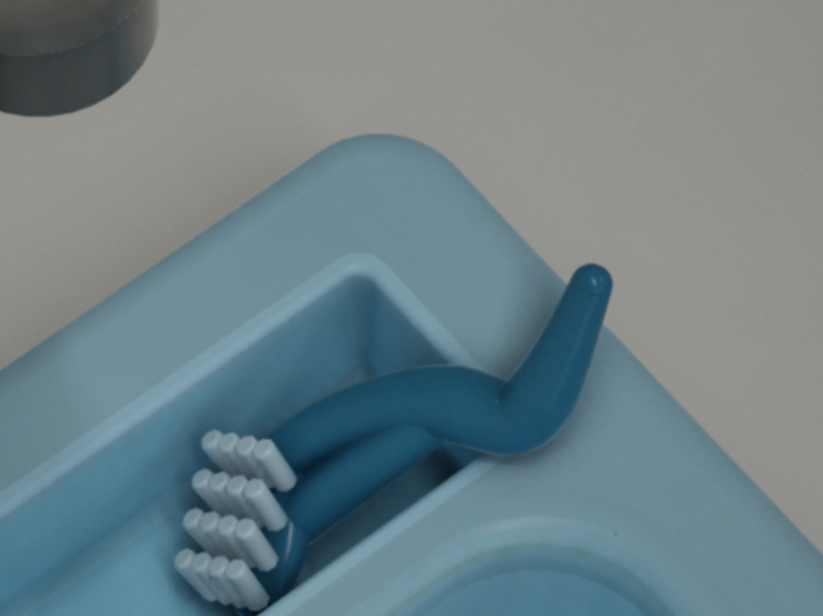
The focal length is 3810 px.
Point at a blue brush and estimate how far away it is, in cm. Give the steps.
Location: (260, 513)
Edge pixels: (174, 559), (609, 298)
Size in the image = √((609 - 174)² + (559 - 298)²) = 507 px
Physical size ≈ 8.7 cm
Distance from the camera = focal length × physical size / size in the image = 3810 × 8.7 / 507 = 65.4 cm
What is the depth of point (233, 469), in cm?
63.6
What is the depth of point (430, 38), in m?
0.773
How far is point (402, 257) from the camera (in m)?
0.641
